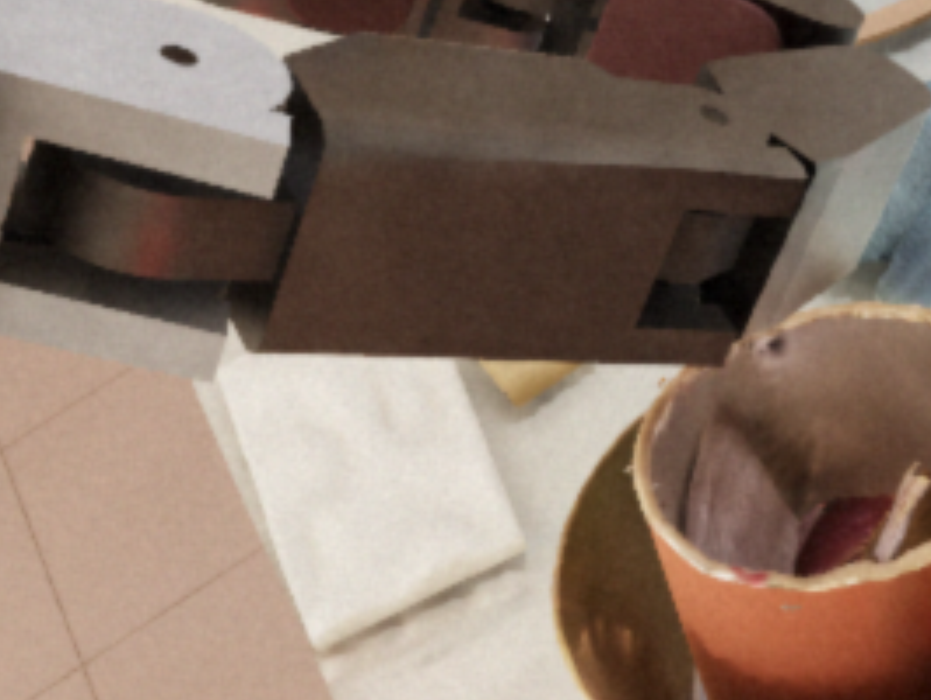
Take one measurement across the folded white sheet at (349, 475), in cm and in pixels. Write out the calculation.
Physical size ≈ 6.7 cm
Edges: (263, 509), (479, 425)
Size in the image = sqrt((479 - 263)^2 + (509 - 425)^2) = 232 px
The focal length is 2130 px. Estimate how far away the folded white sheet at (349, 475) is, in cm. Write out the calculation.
Distance from the camera = focal length * physical size / size in the image = 2130 * 6.7 / 232 = 61.5 cm
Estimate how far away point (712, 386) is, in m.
0.435
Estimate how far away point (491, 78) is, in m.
0.293
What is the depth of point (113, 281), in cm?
26.8
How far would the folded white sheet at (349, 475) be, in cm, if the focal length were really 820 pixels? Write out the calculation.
Distance from the camera = focal length * physical size / size in the image = 820 * 6.7 / 232 = 23.7 cm
